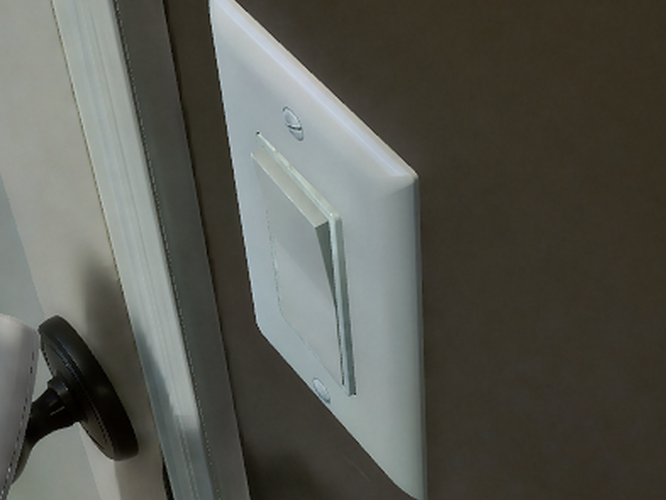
farther from lens, the point at column 226, row 226 or the point at column 548, row 239: point at column 226, row 226
the light switch located at column 304, row 287 depth estimate (cm): 39.6
the point at column 505, row 285 depth (from camera) (cm): 31.8
